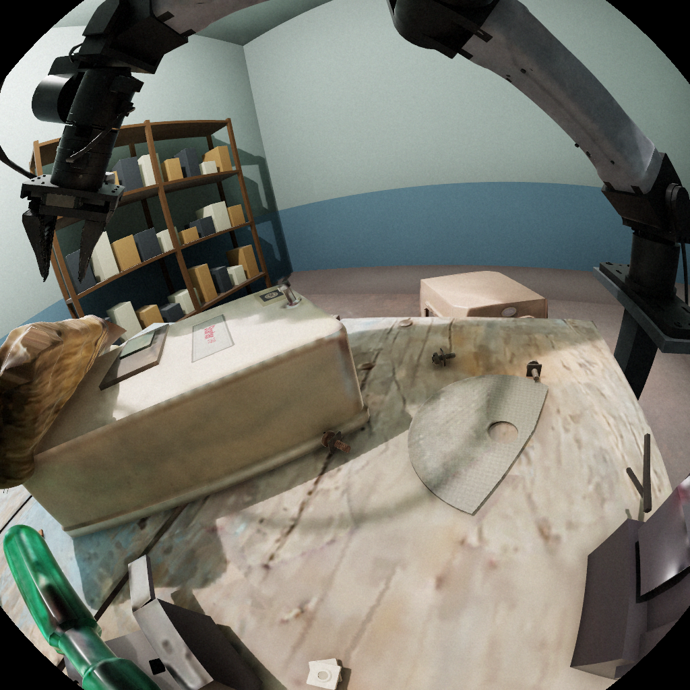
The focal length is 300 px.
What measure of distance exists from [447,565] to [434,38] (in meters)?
0.326

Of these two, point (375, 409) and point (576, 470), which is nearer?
point (576, 470)

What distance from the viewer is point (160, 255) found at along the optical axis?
1.707m

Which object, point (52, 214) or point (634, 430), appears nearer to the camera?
point (634, 430)

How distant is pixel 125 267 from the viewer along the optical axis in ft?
5.006

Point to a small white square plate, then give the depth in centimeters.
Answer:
(318, 676), 5.0 centimeters

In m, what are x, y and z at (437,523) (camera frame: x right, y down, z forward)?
(0.037, 0.072, 0.101)

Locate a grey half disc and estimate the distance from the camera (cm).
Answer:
[453,429], 14.1 cm

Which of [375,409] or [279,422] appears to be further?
[375,409]

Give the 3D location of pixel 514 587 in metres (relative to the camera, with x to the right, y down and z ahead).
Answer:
(0.059, 0.085, 0.068)

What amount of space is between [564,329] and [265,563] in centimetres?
25.7

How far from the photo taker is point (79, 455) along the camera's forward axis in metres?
0.094

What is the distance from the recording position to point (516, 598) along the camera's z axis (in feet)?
0.209

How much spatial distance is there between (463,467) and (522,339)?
0.423ft

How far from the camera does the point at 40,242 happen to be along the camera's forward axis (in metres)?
0.157

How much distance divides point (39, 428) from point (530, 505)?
0.222m

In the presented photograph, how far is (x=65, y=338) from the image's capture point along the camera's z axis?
9.7 centimetres

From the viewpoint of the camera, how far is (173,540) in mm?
106

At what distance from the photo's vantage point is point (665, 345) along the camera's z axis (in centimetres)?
14.7

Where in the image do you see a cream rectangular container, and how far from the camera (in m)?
(157, 455), 0.113 m
